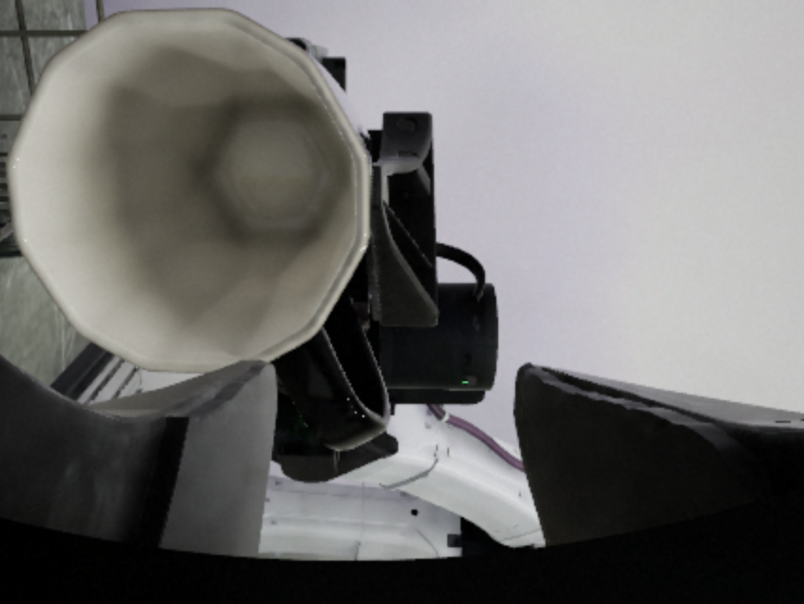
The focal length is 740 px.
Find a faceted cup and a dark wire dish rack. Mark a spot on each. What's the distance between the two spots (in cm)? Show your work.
Faceted cup: pixel (172, 159), depth ≈ 25.5 cm
Dark wire dish rack: pixel (0, 214), depth ≈ 40.1 cm
Difference in the image plane ≈ 12.6 cm
Depth difference = 40.1 − 25.5 = 14.6 cm
Total distance = √(difference in the image plane² + depth difference²) = √(12.6² + 14.6²) = 19.3 cm
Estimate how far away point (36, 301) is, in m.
0.63
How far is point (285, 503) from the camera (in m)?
0.59
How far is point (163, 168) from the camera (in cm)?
24.9
